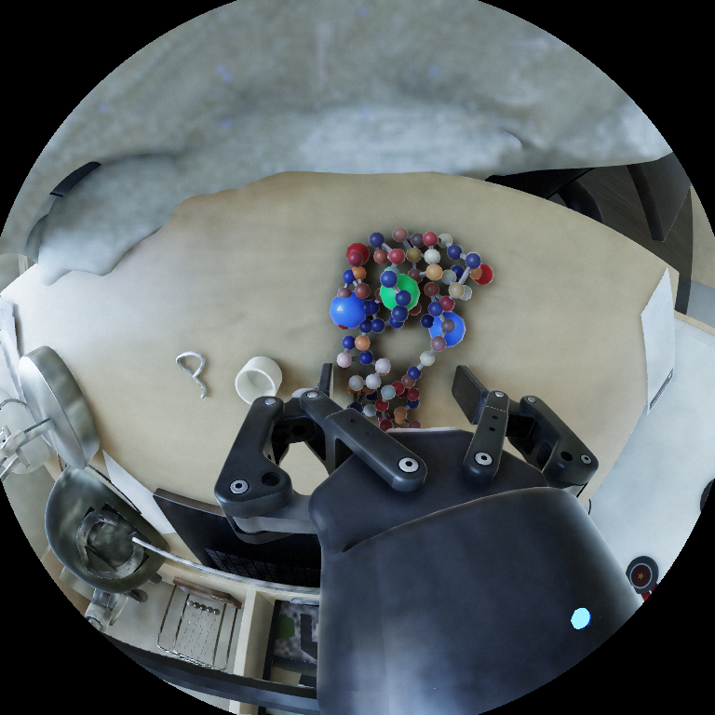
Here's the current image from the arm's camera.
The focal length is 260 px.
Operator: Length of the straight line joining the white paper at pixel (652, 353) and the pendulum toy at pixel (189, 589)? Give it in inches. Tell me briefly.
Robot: ~36.3 inches
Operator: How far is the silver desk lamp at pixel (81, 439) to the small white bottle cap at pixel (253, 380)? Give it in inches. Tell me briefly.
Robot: About 9.8 inches apart.
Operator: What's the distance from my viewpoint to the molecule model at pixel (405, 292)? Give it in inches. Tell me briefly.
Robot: The camera is 4.7 inches from the molecule model at pixel (405, 292).
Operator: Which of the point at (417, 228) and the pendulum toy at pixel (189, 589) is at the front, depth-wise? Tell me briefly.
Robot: The point at (417, 228) sits closer.
